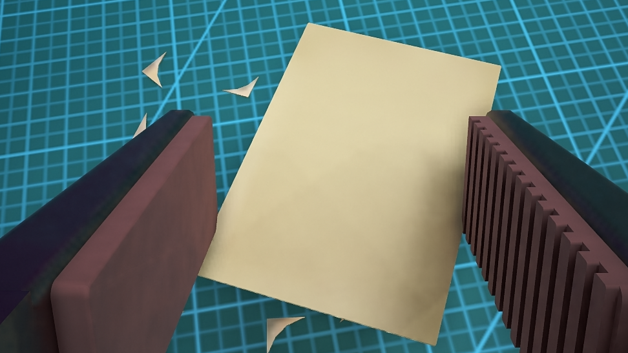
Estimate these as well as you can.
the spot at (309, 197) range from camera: 11.1 cm
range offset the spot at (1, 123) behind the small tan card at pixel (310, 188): 6.6 cm
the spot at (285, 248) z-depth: 10.7 cm
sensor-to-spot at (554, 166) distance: 7.6 cm
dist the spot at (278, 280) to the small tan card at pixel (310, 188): 1.7 cm
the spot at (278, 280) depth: 10.4 cm
